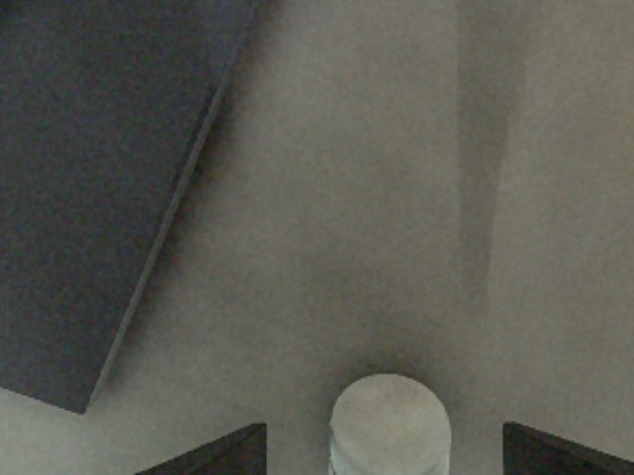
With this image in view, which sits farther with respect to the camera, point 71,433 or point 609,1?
point 71,433

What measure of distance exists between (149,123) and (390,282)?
6.4 cm

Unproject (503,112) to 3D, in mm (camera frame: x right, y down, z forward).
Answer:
(42, -28, 68)

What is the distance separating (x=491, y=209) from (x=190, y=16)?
0.074 meters

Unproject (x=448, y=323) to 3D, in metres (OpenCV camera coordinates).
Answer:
(0.035, 0.021, 0.090)

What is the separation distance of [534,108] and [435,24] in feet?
0.093

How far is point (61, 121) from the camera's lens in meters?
0.074

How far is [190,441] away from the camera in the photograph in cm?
11.4

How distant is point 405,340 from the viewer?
0.093 m

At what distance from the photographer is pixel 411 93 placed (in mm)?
70

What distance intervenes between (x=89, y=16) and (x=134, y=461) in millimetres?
116

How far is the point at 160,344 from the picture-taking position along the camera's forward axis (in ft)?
0.336

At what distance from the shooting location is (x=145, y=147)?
74 mm

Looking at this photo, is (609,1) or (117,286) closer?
(609,1)

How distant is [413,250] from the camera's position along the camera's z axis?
0.083 meters

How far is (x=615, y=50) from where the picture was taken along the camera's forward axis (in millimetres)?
60

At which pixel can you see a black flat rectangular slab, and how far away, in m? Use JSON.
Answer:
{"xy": [7, 185], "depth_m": 0.081}
